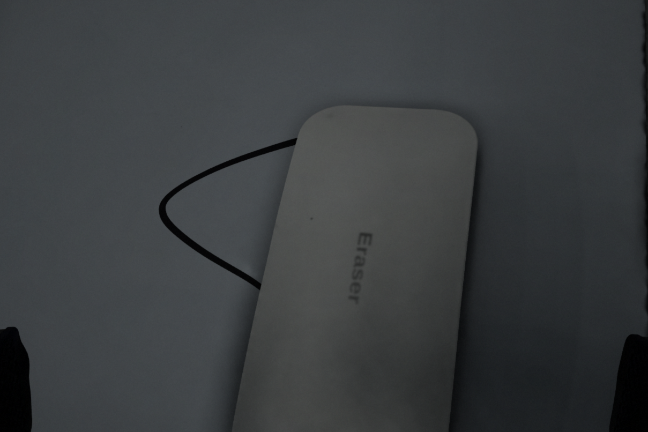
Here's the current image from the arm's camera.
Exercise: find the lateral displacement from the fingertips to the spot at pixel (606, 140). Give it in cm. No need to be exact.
Right by 10 centimeters.

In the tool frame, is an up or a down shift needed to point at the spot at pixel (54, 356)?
Down.

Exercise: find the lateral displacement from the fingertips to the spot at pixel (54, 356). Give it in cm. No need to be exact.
Left by 9 centimeters.

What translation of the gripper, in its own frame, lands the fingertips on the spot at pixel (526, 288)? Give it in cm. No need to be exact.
Right by 7 centimeters, down by 3 centimeters and forward by 10 centimeters.

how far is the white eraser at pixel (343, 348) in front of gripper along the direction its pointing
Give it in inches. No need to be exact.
About 3 inches.

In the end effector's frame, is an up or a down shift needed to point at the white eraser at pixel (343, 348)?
Down.

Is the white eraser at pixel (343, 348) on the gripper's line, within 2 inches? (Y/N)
Y.

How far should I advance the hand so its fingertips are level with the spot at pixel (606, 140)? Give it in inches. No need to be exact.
About 5 inches.

